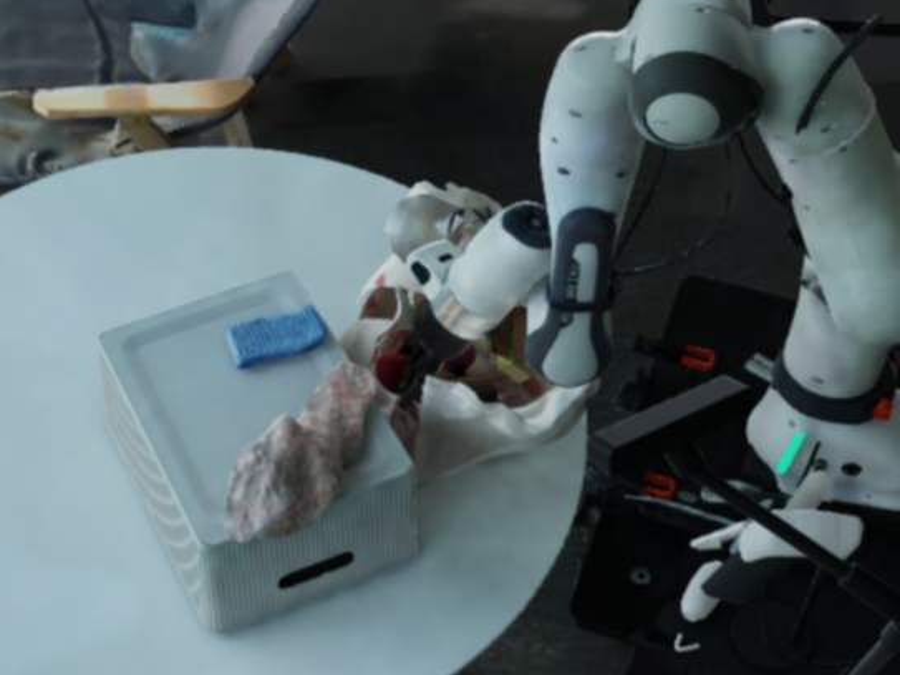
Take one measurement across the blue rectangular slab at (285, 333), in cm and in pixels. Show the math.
True size ≈ 11.7 cm
Edges: (230, 349), (322, 323)
Size in the image = √((322 - 230)² + (349 - 323)²) = 96 px
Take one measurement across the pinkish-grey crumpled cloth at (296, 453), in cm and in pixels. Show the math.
True size ≈ 10.9 cm
Edges: (270, 425), (336, 495)
Size in the image = √((336 - 270)² + (495 - 425)²) = 96 px
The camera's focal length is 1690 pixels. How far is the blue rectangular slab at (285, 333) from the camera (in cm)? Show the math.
Depth = focal length × true size / size in the image = 1690 × 11.7 / 96 = 206.0 cm
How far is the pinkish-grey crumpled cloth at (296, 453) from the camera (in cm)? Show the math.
Depth = focal length × true size / size in the image = 1690 × 10.9 / 96 = 191.9 cm
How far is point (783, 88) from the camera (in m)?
1.614
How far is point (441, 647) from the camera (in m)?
1.952
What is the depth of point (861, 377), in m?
1.896
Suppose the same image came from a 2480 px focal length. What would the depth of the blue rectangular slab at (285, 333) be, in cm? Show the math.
Depth = focal length × true size / size in the image = 2480 × 11.7 / 96 = 302.2 cm
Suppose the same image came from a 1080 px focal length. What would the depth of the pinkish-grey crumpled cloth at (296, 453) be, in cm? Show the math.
Depth = focal length × true size / size in the image = 1080 × 10.9 / 96 = 122.6 cm
